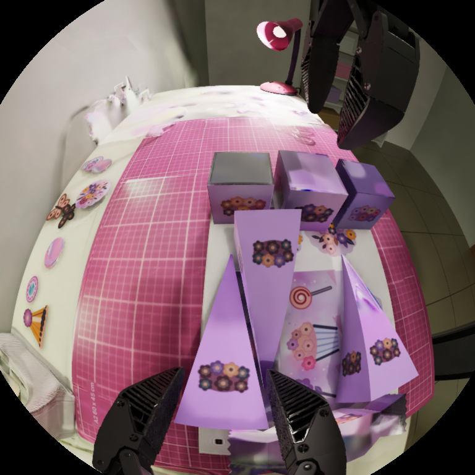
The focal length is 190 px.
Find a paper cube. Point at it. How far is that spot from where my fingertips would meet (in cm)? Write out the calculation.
Where the fingertips would meet: at (225, 368), depth ≈ 11.8 cm
Paper cube: at (246, 175), depth ≈ 16.7 cm
Ahead = object depth - fingertip depth = 16.7 - 11.8 = 4.9 cm
Right of the fingertips ≈ 1.8 cm
Down from the fingertips ≈ -15.6 cm
Straight-line distance = √(ahead² + right² + down²) = √(4.9² + 1.8² + (-15.6)²) = 16.5 cm
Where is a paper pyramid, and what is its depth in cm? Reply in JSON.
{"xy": [222, 351], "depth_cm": 11.1}
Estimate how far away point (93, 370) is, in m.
0.120
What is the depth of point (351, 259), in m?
0.188
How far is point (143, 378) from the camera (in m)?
0.125
